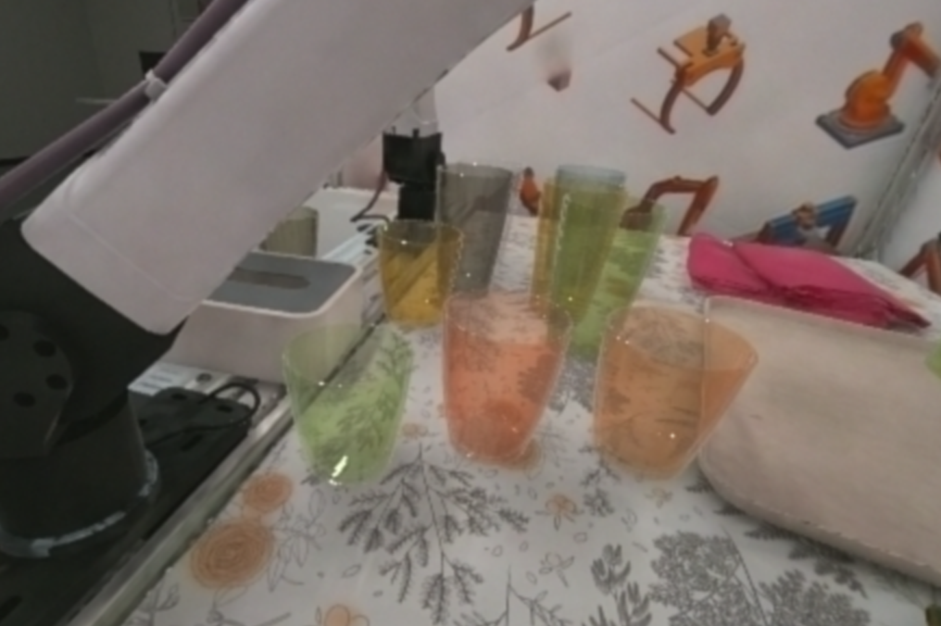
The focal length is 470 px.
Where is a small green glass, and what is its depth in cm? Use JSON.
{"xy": [366, 407], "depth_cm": 24.5}
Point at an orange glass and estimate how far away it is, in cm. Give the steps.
Pixel: (676, 357)
Opposite edges: (636, 476), (691, 313)
Size in pixels = sqrt((691 - 636)^2 + (476 - 313)^2) = 172 px
Real size ≈ 11.5 cm
Distance from the camera = focal length * real size / size in pixels = 470 * 11.5 / 172 = 31.4 cm
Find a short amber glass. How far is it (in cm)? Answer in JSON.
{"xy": [429, 279], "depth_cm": 43.7}
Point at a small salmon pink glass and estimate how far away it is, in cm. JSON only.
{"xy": [505, 348], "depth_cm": 24.9}
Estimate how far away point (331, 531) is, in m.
0.252
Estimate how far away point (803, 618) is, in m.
0.226
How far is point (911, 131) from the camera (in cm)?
78.7
